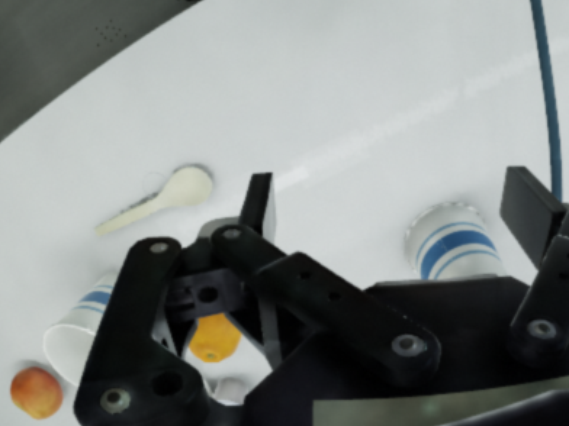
1. At what distance from the camera does the pale spoon seen at (198, 186) appear? In centimeters, please.
41.5 cm
2. For the red orange fruit seen at (26, 391) and the point at (141, 34), which is farther from the camera?
the point at (141, 34)
3. For this image, determine the depth of the blue cable seen at (539, 18). In centimeters, please.
24.7 cm
4. What depth would a depth sensor at the camera report for the point at (482, 331)? In centimeters, please.
8.1 cm
